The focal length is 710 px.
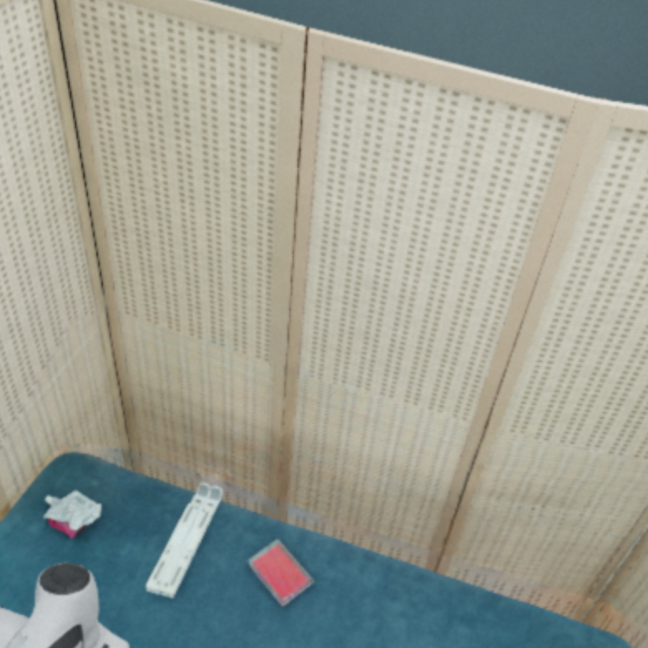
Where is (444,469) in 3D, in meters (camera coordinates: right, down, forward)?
(0.308, 0.370, 1.782)

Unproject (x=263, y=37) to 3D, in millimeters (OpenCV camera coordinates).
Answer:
(-101, -488, 1244)

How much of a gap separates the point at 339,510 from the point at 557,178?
3.975 ft

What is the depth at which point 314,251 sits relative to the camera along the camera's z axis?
4.905 feet

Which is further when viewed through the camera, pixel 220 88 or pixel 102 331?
pixel 102 331

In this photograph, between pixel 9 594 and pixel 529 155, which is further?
pixel 9 594

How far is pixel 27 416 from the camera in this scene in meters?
1.66

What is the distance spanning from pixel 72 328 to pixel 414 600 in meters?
1.01

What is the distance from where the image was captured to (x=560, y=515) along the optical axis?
1.85m

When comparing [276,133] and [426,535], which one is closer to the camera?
[276,133]

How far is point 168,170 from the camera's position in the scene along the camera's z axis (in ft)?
4.96

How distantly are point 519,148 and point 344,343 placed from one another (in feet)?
2.01

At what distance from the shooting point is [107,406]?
2.02 m

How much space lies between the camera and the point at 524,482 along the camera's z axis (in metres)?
1.77

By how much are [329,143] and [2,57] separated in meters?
0.58

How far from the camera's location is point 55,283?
162.7 cm

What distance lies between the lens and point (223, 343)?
177.6cm
